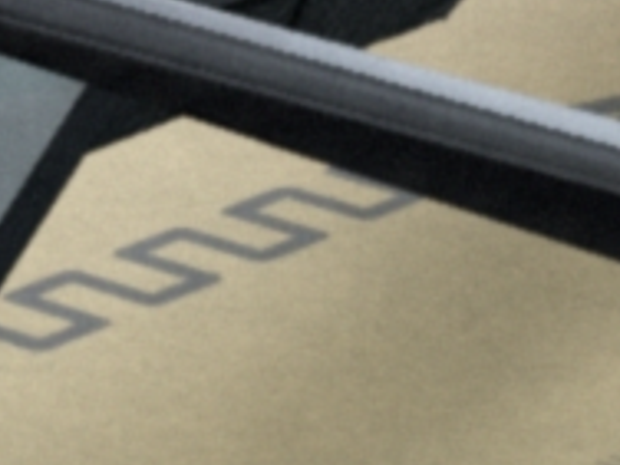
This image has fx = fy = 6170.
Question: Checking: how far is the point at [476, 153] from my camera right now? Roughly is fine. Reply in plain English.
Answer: Roughly 0.20 m.

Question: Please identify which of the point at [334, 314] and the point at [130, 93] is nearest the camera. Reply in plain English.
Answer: That's the point at [130, 93].

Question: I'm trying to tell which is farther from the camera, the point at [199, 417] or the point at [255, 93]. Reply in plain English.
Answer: the point at [199, 417]

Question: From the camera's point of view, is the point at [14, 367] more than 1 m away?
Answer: no

